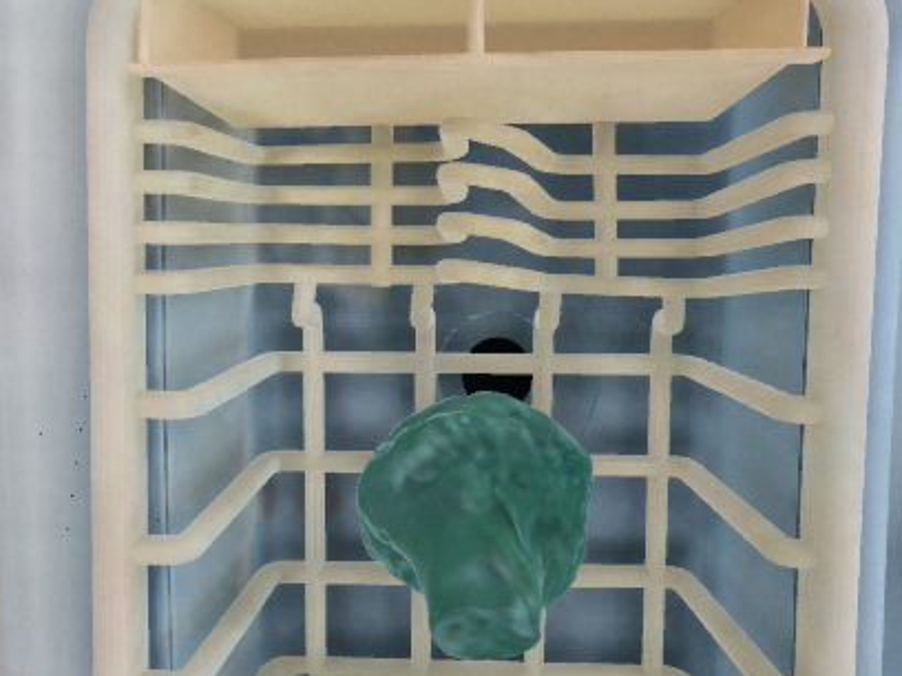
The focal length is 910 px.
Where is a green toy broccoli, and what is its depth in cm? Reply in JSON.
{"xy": [498, 520], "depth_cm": 16.6}
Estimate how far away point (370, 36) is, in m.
0.19
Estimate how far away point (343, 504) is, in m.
0.22
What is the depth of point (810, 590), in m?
0.16
